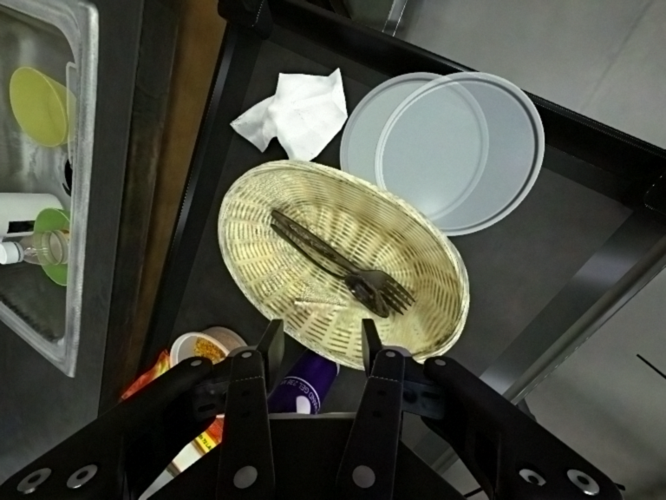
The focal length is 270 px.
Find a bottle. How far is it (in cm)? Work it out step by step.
Pixel: (47, 246)
Edges: (40, 231), (43, 265)
Size in pixels = sqrt((43 - 40)^2 + (265 - 231)^2) = 34 px
Physical size ≈ 5.6 cm
Depth = focal length * physical size / size in pixels = 270 * 5.6 / 34 = 44.5 cm
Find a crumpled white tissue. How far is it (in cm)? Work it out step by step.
Pixel: (297, 127)
Edges: (261, 151), (339, 72)
Size in pixels = sqrt((339 - 261)^2 + (151 - 72)^2) = 111 px
Physical size ≈ 10.6 cm
Depth = focal length * physical size / size in pixels = 270 * 10.6 / 111 = 25.8 cm
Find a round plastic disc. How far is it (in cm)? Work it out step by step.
Pixel: (485, 142)
Edges: (400, 103), (527, 193)
Size in pixels = sqrt((527 - 400)^2 + (193 - 103)^2) = 156 px
Physical size ≈ 11.7 cm
Depth = focal length * physical size / size in pixels = 270 * 11.7 / 156 = 20.2 cm
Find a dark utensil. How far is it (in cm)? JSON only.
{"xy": [366, 288], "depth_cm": 26.7}
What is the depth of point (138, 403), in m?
0.084
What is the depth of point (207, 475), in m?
0.064
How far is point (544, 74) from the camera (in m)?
0.818
